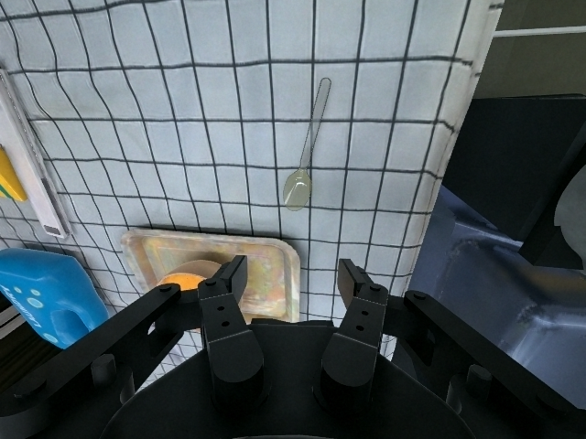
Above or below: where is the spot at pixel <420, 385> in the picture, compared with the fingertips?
The spot at pixel <420, 385> appears below the fingertips in the picture.

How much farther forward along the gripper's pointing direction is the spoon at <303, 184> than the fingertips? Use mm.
Approximately 110 millimetres.

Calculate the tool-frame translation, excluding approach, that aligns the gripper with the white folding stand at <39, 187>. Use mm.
Go 335 millimetres left and 48 millimetres up.

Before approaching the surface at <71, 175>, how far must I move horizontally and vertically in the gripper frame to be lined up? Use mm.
Shift 295 millimetres left and 64 millimetres up.

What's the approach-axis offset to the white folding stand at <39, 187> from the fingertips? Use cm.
The white folding stand at <39, 187>: 15.1 centimetres.

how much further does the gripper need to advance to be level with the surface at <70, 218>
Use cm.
Looks like 18.1 centimetres.

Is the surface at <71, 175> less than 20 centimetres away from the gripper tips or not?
No

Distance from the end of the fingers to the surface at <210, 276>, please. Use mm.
159 millimetres.

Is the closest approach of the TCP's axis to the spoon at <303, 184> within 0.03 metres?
No

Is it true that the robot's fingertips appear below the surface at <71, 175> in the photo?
Yes.

